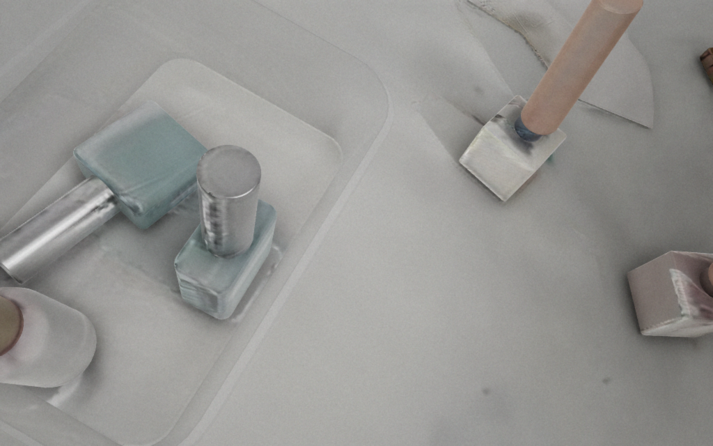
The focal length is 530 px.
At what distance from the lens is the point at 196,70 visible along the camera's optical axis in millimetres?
228

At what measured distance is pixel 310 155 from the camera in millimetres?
222

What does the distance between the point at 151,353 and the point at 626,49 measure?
11.16 inches

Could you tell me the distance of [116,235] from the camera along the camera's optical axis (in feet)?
0.627

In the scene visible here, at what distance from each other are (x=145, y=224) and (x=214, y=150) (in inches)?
2.83

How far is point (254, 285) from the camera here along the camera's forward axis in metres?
0.194

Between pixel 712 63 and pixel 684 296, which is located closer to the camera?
pixel 684 296

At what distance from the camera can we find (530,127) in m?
0.207

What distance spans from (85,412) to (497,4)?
268 millimetres

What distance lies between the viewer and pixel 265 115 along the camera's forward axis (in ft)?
0.741

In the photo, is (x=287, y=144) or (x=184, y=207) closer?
(x=184, y=207)

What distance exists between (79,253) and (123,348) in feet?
0.124

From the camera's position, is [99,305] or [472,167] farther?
[472,167]

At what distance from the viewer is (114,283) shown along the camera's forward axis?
18.4cm

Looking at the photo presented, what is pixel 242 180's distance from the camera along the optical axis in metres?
0.128

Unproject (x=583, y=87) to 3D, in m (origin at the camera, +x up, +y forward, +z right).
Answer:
(0.047, 0.184, 0.078)

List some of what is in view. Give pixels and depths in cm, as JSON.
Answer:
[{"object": "light blue bottle", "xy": [138, 150], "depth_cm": 18.5}, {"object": "polish bottle", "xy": [656, 295], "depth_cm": 21.4}, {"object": "white bottle", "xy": [34, 362], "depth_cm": 13.8}]

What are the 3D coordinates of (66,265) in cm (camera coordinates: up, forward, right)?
(-1.4, 18.3, -9.9)
